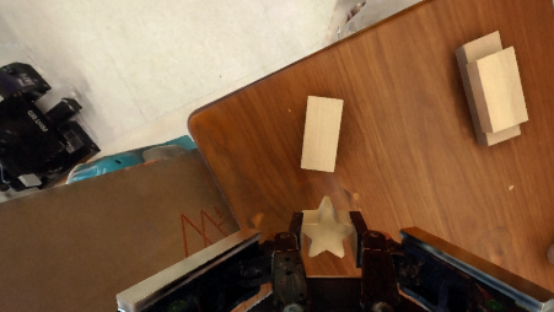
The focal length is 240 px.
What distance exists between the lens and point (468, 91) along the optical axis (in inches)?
7.66

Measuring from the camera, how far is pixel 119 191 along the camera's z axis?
201 millimetres

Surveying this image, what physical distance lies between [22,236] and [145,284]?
0.362 feet

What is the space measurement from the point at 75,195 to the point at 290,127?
0.160 meters

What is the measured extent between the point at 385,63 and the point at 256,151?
0.475 ft

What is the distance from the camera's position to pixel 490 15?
19.0cm

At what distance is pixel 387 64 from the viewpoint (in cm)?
21.3

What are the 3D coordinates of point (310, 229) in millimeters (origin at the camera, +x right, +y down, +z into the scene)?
(23, 46, 146)

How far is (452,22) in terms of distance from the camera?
0.648 feet

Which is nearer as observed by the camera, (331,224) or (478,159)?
(331,224)

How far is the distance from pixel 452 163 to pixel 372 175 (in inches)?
3.06

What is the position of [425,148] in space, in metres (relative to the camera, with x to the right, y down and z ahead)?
(0.145, -0.008, 0.213)

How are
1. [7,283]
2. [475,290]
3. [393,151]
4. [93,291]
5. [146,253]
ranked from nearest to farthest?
[475,290] → [7,283] → [93,291] → [146,253] → [393,151]

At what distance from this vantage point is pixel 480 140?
0.196m

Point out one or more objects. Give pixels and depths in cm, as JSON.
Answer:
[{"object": "wooden star-shaped block", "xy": [321, 226], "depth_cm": 14.4}]

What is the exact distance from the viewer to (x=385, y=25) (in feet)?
0.689

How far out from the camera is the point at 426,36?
0.667 ft

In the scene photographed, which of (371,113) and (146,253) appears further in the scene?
(371,113)
